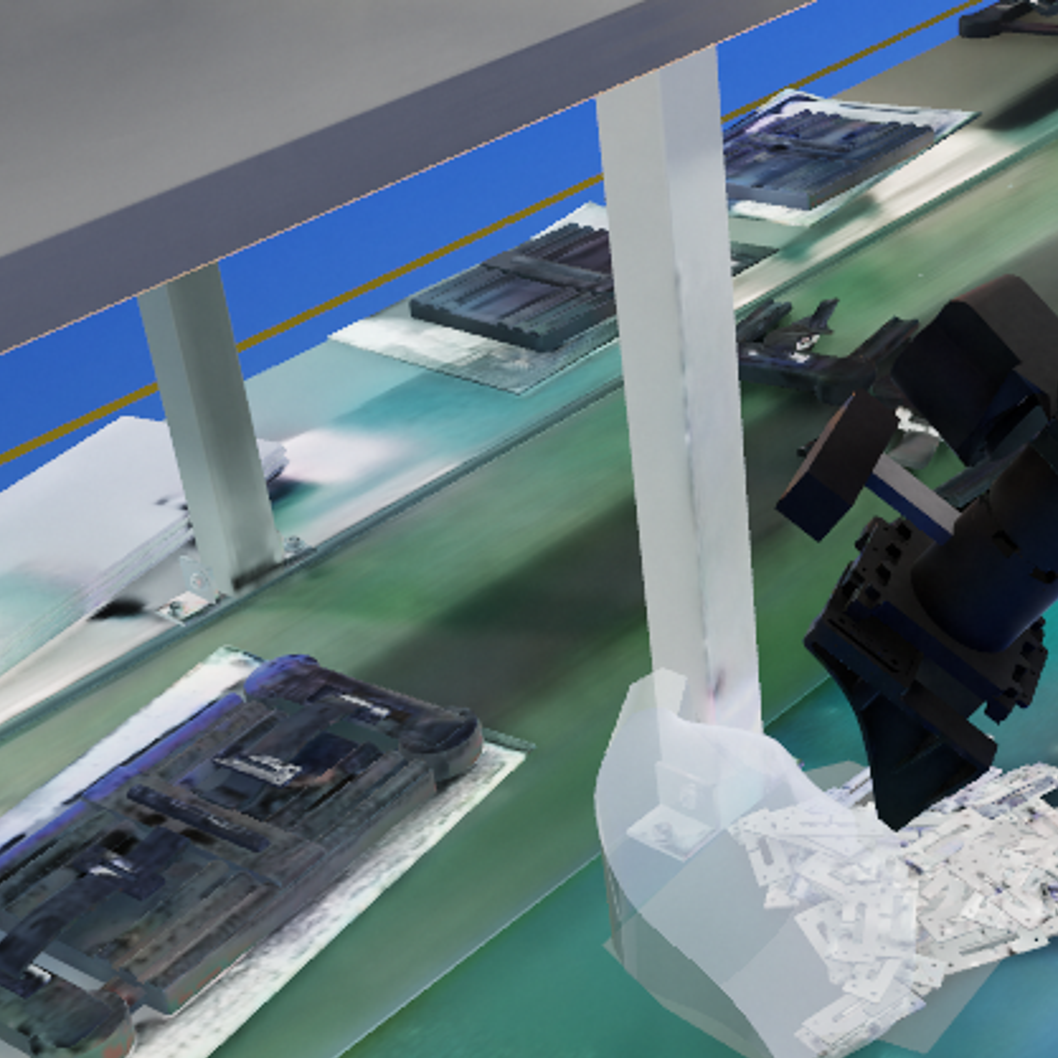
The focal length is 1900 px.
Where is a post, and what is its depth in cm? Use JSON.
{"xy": [701, 633], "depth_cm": 100.3}
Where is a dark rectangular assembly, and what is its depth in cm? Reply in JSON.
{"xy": [267, 785], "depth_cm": 112.7}
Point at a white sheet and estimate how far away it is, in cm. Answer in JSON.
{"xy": [171, 1049], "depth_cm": 96.6}
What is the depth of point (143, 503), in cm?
146.3
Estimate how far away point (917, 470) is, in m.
1.402
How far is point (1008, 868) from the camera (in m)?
0.987
